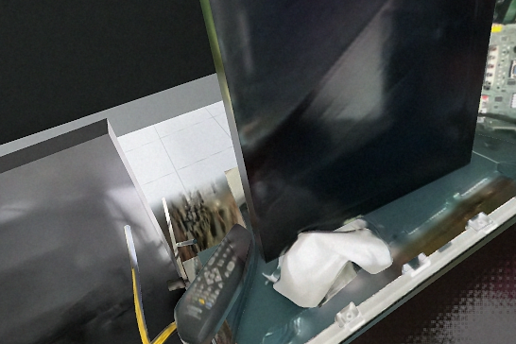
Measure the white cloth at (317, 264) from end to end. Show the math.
Actual size ≈ 15.4 cm
Edge pixels: (275, 290), (374, 232)
Size in the image = √((374 - 275)² + (290 - 232)²) = 115 px
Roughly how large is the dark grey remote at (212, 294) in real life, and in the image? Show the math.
Actual size ≈ 16.9 cm
Edge pixels: (181, 341), (252, 235)
Size in the image = √((252 - 181)² + (341 - 235)²) = 128 px
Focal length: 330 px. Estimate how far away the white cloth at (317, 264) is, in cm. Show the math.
Depth = focal length × actual size / size in the image = 330 × 15.4 / 115 = 44.2 cm
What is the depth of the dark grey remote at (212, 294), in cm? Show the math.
Depth = focal length × actual size / size in the image = 330 × 16.9 / 128 = 43.6 cm
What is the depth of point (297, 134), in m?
0.416
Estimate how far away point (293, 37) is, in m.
0.363
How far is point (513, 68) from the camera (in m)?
0.591
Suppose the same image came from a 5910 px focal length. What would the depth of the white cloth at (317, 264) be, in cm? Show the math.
Depth = focal length × actual size / size in the image = 5910 × 15.4 / 115 = 791.4 cm
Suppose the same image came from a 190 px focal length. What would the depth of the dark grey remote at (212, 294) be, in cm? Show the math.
Depth = focal length × actual size / size in the image = 190 × 16.9 / 128 = 25.1 cm
